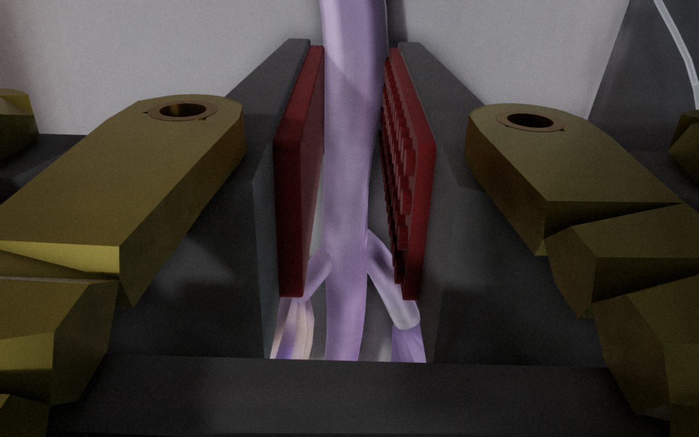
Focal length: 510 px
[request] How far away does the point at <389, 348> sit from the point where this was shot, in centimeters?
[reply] Around 15.5 cm
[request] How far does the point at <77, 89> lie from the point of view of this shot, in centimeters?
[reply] Around 13.9 cm
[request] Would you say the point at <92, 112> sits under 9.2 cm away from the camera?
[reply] No
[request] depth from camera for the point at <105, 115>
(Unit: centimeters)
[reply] Around 14.0 cm
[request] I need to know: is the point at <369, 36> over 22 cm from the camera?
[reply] No
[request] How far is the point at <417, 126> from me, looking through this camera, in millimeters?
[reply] Around 61 mm
